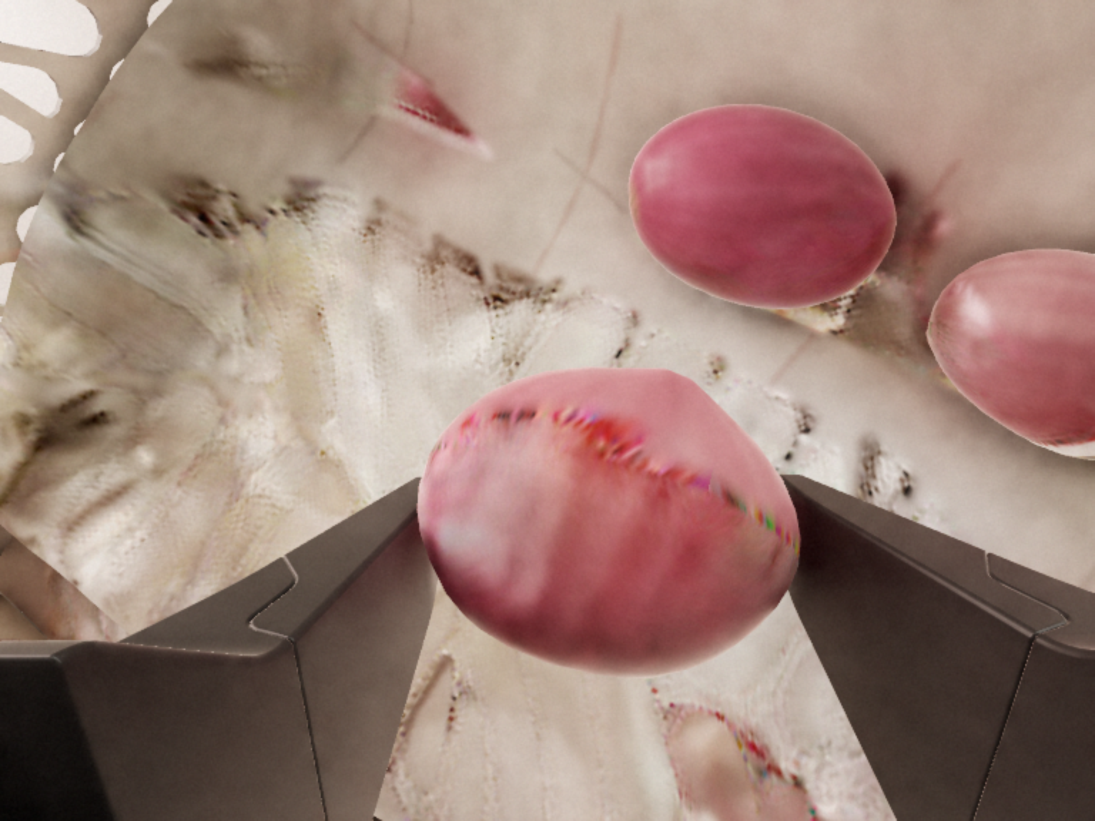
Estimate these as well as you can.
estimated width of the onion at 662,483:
4.3cm.
